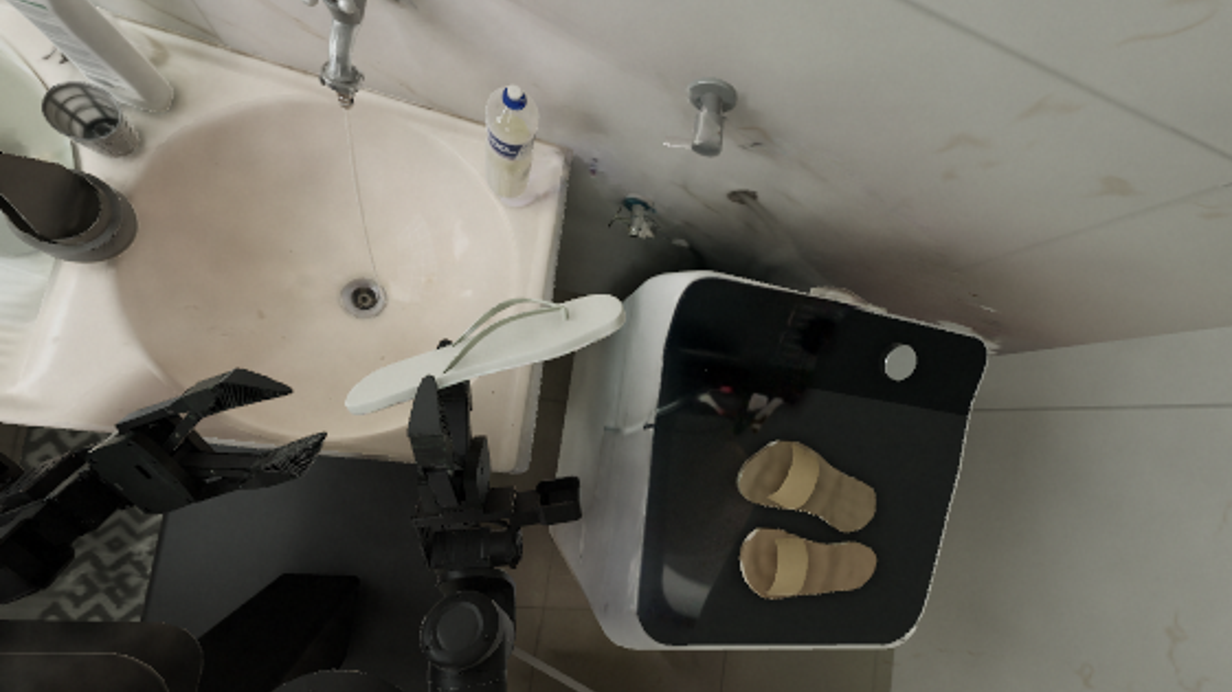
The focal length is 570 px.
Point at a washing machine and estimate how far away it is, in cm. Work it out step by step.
Location: (695, 561)
Edges: (771, 645), (815, 388)
Size in the image = √((815 − 771)² + (645 − 388)²) = 261 px
Physical size ≈ 43.1 cm
Depth = focal length × physical size / size in the image = 570 × 43.1 / 261 = 94.1 cm
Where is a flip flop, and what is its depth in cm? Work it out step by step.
Location: (528, 341)
Edges: (360, 380), (621, 301)
Size in the image = √((621 − 360)² + (380 − 301)²) = 273 px
Physical size ≈ 26.5 cm
Depth = focal length × physical size / size in the image = 570 × 26.5 / 273 = 55.3 cm
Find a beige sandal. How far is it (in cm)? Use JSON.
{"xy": [769, 561], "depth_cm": 89.9}
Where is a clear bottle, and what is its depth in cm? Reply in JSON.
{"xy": [504, 139], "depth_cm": 66.9}
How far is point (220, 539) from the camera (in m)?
1.141
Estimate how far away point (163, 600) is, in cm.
110.5
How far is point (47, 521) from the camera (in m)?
0.462
